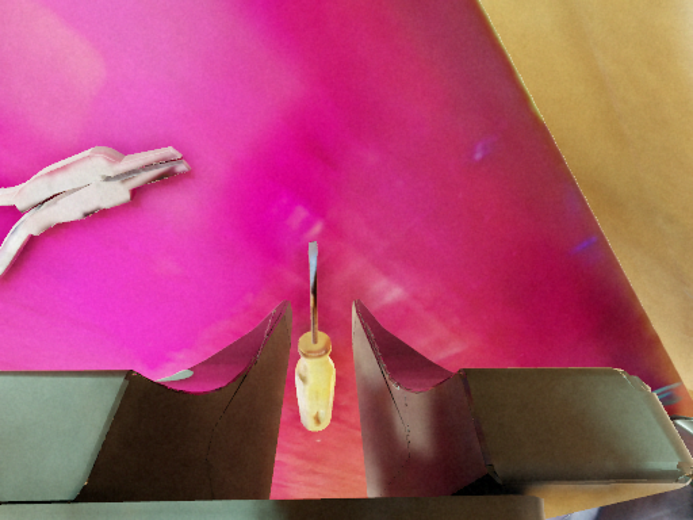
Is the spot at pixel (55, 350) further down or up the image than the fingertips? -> Down.
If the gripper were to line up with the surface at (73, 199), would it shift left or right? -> Left.
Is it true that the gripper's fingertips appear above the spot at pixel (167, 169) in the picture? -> No.
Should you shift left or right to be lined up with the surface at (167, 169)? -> Left.
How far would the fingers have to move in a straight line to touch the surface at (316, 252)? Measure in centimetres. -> 1.9 cm.
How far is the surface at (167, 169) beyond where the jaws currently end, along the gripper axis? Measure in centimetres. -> 1.5 cm.
